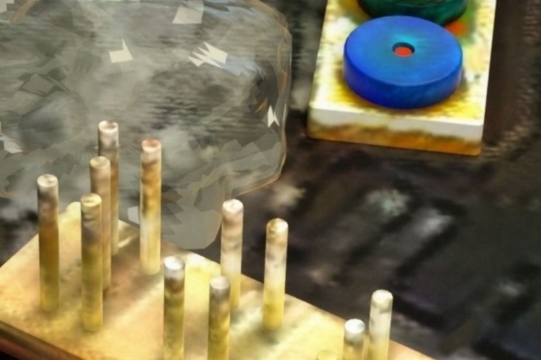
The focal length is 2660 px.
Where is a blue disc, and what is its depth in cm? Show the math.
Location: (412, 72)
Endpoints: (342, 62), (461, 62)
Apparent span = 461 − 342 = 119 px
Physical span ≈ 3.6 cm
Distance = focal length × physical span / apparent span = 2660 × 3.6 / 119 = 80.5 cm
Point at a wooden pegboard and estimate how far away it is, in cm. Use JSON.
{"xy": [189, 310], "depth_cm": 72.8}
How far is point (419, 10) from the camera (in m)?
0.824
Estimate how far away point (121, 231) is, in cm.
75.1
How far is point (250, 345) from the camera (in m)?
0.719
